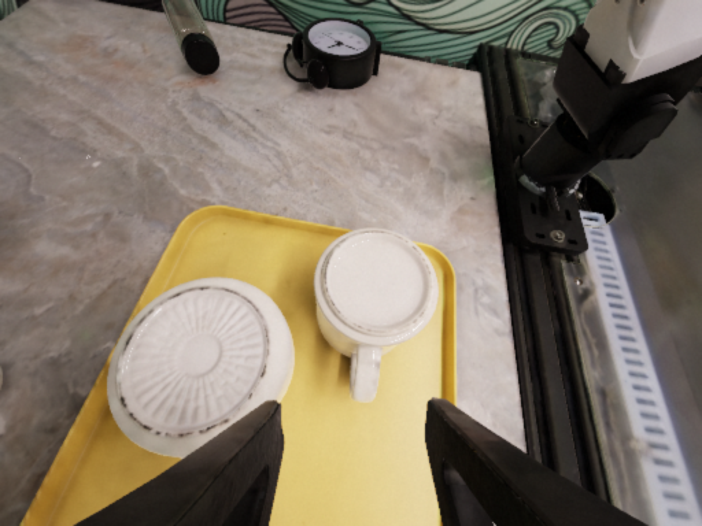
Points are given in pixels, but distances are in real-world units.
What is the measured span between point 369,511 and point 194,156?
1.225 ft

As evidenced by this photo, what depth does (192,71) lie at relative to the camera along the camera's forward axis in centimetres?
37.3

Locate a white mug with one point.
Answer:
(392,276)

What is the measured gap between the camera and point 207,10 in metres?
0.48

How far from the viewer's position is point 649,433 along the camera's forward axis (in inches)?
8.96

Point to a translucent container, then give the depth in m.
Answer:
[188, 14], 0.351 m

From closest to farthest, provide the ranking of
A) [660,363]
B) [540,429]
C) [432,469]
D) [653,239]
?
[432,469], [540,429], [660,363], [653,239]

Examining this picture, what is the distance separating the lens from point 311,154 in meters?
0.33

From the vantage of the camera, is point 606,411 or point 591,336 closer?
point 606,411

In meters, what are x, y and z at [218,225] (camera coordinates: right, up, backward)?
(-0.133, 0.038, -0.272)

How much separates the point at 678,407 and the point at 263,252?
39.9 cm

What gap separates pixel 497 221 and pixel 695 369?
0.735 feet

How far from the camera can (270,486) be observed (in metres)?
0.06

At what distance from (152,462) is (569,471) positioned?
313 mm

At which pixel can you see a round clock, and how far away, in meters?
(351, 65), 0.357 meters

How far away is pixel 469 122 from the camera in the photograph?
38.3 cm

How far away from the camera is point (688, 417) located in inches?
9.31

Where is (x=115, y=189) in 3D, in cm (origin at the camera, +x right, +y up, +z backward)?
(-24.6, 7.7, -28.3)

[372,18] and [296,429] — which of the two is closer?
[296,429]

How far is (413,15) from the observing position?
17.88 inches
